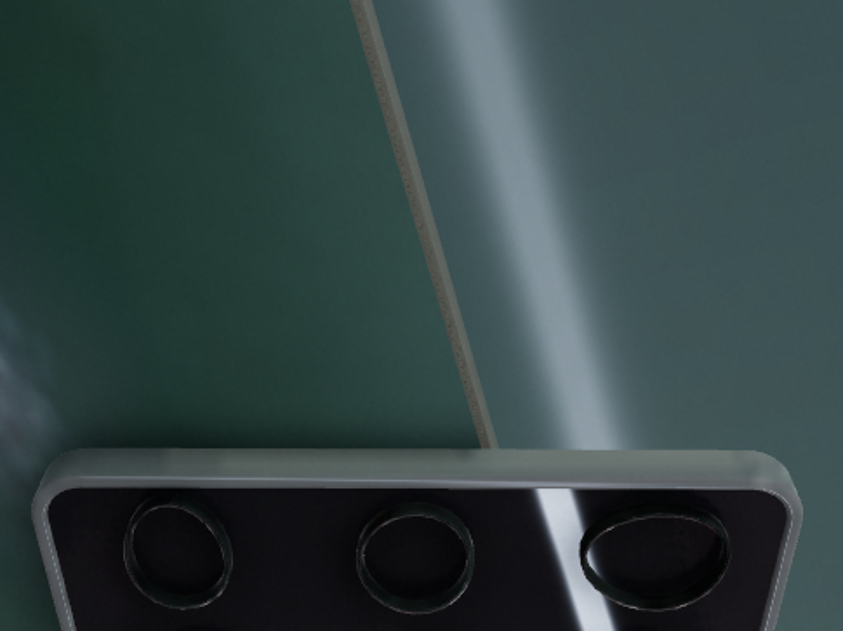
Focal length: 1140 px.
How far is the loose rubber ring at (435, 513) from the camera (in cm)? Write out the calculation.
True size ≈ 2.5 cm
Edge pixels: (356, 557), (474, 557)
Apparent size = 474 − 356 = 118 px
Distance from the camera = focal length × true size / apparent size = 1140 × 2.5 / 118 = 24.2 cm
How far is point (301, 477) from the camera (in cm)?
23.1
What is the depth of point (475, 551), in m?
0.243
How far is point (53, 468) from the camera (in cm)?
23.6
